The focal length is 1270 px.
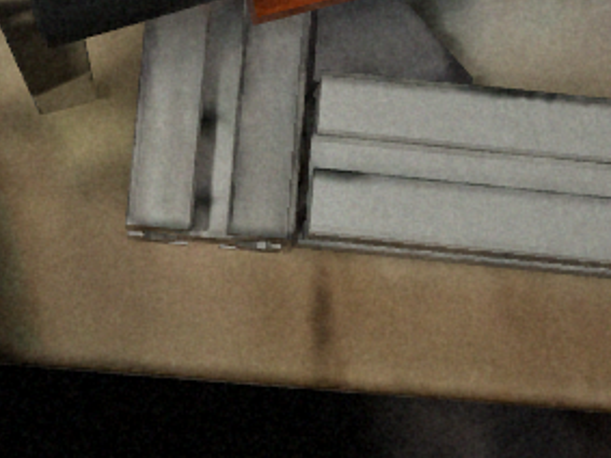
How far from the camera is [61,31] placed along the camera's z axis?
0.709ft

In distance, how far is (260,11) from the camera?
10.18 inches

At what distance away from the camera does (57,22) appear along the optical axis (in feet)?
0.700

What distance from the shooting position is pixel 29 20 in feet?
0.770

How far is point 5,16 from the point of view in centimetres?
22.8
